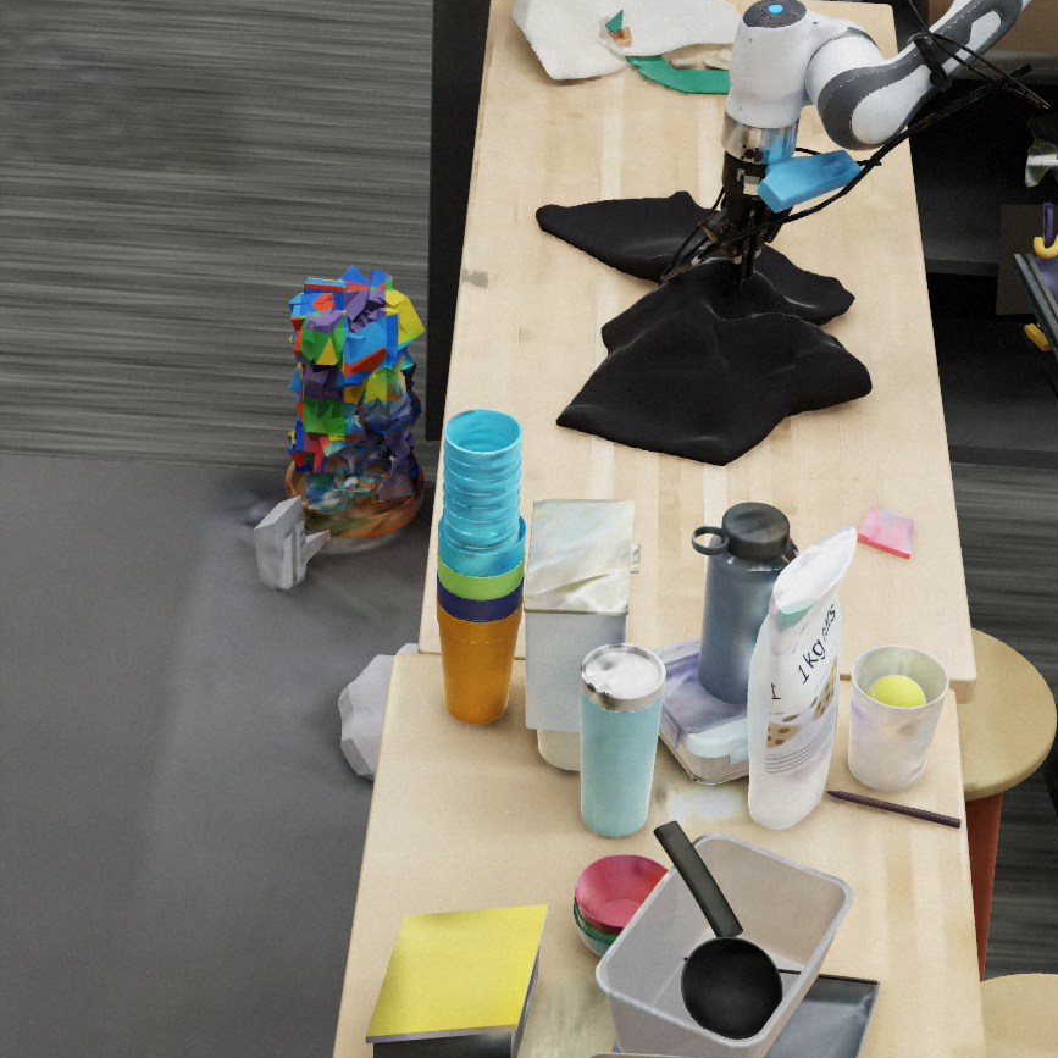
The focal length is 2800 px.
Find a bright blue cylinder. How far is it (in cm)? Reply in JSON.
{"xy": [469, 439], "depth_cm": 274.8}
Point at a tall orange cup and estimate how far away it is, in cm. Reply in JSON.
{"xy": [472, 647], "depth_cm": 281.9}
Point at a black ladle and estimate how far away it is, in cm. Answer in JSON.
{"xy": [740, 975], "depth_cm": 256.3}
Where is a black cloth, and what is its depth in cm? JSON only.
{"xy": [770, 355], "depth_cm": 336.7}
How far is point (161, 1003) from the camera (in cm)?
391.6
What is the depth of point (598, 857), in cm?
275.7
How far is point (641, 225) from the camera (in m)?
3.657
